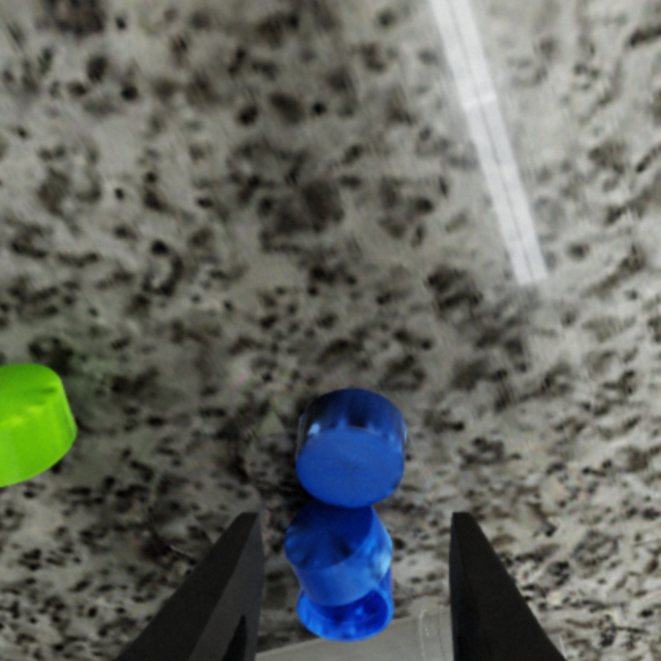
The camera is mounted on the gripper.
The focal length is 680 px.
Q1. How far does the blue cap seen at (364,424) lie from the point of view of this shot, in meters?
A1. 0.129 meters

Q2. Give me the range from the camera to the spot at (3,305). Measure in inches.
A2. 5.2 inches

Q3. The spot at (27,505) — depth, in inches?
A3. 6.3 inches

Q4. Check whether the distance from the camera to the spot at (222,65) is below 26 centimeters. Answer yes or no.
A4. Yes

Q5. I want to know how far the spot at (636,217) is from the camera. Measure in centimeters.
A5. 11.2 centimeters

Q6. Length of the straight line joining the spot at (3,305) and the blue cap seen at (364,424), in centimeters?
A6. 7.1 centimeters

